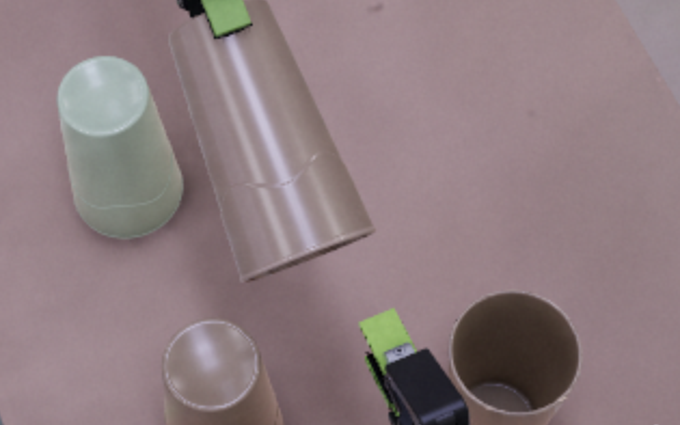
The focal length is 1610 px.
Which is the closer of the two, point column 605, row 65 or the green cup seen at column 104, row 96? the green cup seen at column 104, row 96
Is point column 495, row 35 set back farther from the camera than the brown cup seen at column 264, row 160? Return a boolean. true
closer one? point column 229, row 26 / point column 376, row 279 point column 229, row 26
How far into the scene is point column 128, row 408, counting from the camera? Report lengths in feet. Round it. 4 ft
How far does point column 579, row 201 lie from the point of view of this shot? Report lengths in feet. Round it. 4 ft
